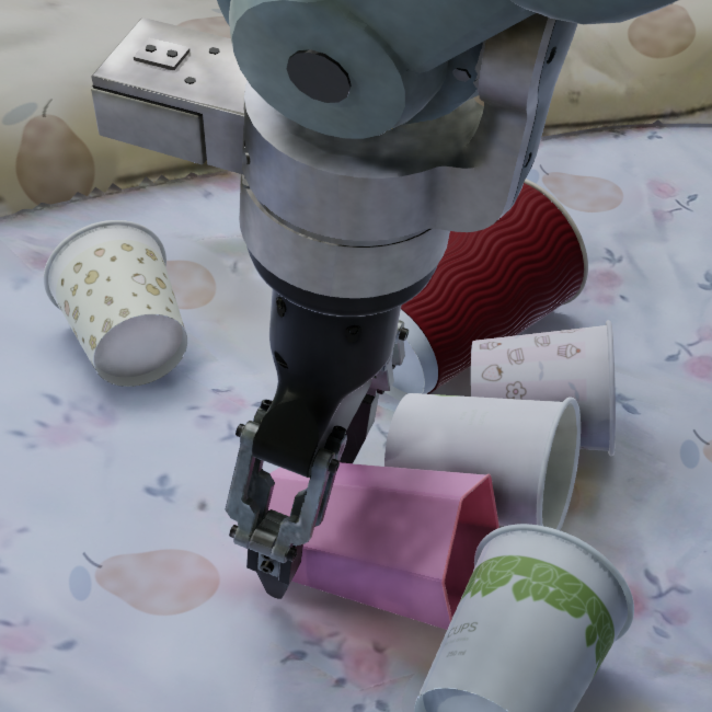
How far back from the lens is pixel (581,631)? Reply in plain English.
50.6cm from the camera.
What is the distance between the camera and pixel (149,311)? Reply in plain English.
Close to 68.3cm.
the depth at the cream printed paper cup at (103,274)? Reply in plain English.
Maybe 69.7cm.
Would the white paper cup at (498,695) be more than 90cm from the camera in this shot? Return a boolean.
False
